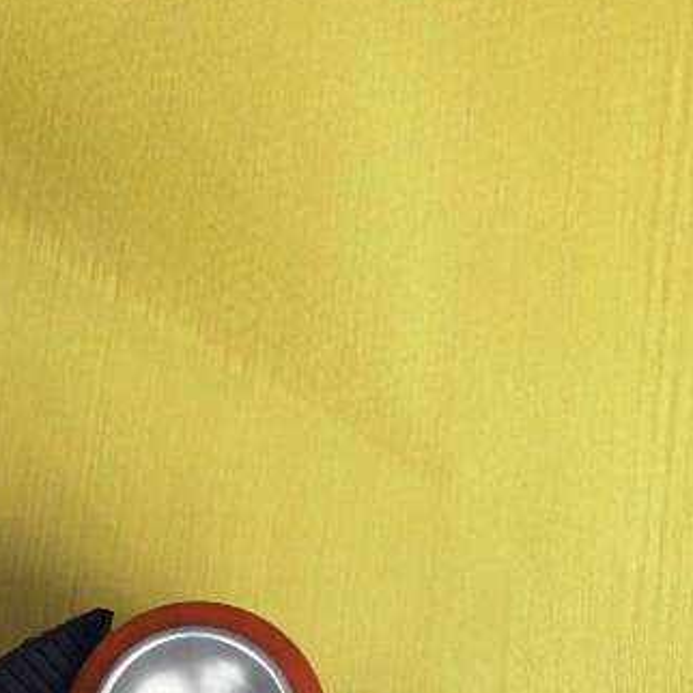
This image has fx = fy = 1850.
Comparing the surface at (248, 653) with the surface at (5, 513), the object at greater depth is the surface at (5, 513).
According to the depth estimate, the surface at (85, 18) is 65.2cm from the camera.
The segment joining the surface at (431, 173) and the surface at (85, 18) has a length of 13.4cm.
